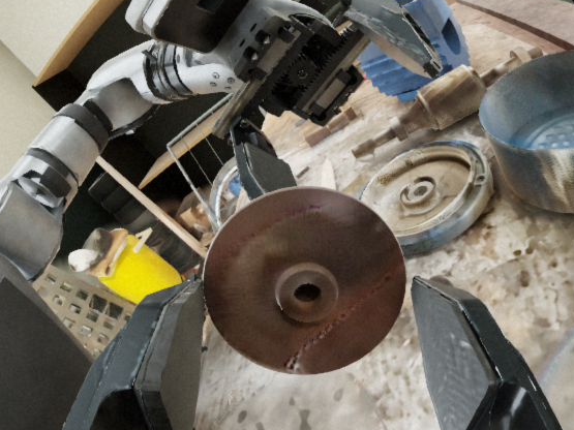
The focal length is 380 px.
Question: Kindly provide the distance between the reddish-brown round disc near (x=310, y=256) and the motor rotor near (x=459, y=85).
Answer: 28.4 centimetres

Question: What's the camera's distance to the motor rotor?
Answer: 28.0 centimetres

Question: Find the distance between the reddish-brown round disc and the camera.
Answer: 10.3 centimetres

Question: For my lab report, what is the width of the reddish-brown round disc?
Answer: 6.0 centimetres

